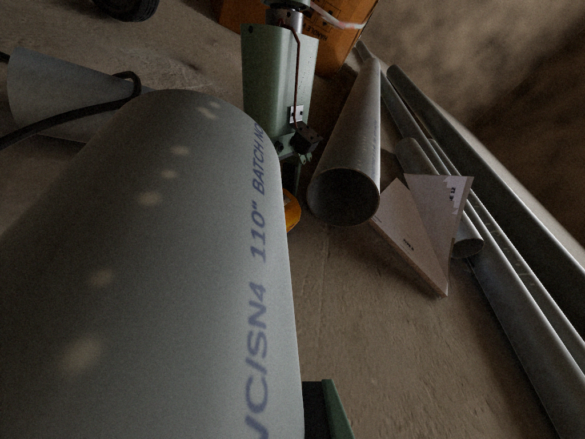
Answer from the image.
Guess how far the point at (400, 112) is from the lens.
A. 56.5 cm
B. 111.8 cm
B
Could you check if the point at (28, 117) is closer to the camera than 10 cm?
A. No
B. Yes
A
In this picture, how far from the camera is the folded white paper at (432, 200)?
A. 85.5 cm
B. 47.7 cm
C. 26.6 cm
B
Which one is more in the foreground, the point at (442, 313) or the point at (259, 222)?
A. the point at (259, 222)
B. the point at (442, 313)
A
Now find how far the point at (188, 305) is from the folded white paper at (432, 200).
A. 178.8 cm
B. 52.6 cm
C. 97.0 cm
B
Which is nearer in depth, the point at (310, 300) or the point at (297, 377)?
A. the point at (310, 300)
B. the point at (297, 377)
B
